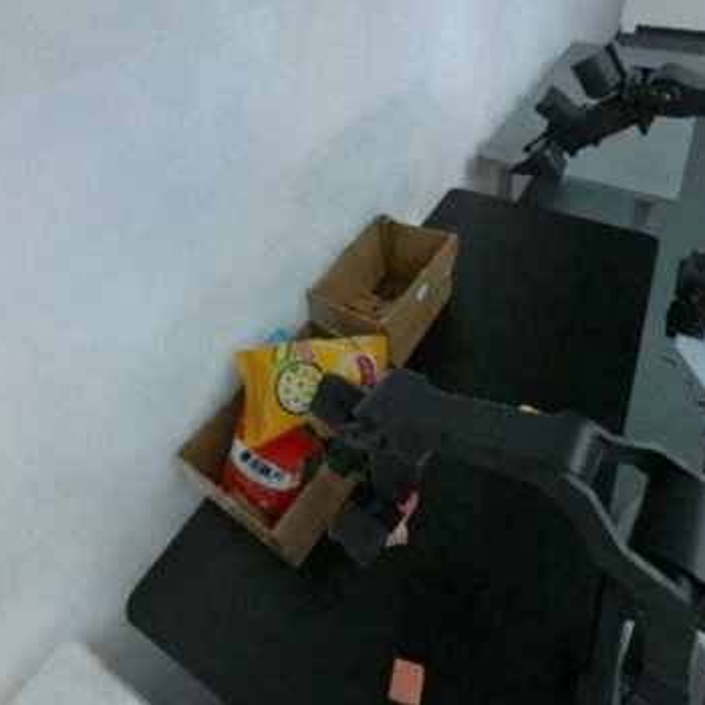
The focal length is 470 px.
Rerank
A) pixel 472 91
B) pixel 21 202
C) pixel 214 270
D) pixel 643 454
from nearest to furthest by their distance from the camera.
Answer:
pixel 643 454 → pixel 21 202 → pixel 214 270 → pixel 472 91

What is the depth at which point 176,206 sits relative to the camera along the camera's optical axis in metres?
0.584

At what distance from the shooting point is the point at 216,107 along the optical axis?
564 millimetres

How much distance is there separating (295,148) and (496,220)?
711 millimetres

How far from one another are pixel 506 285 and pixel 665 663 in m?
0.788

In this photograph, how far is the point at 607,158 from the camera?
1250 mm

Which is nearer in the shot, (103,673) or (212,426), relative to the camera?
(103,673)

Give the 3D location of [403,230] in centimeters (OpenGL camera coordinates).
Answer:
(11.8, 28.0, -99.0)

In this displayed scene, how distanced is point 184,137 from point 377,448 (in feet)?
1.367

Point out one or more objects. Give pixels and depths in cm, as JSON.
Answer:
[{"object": "brown cardboard box", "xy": [395, 248], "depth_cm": 105.4}]

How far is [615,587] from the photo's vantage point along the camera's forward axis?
114.8 cm

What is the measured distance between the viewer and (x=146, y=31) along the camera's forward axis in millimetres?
455

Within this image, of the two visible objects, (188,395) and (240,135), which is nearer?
(240,135)

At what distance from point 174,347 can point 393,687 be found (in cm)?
50.2

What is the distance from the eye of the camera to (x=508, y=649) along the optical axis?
0.699m

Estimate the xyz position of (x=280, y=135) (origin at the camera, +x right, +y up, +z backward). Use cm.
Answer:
(-10.4, 33.5, -67.6)

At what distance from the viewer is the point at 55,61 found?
41.0 cm

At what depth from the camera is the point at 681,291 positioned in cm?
74.7
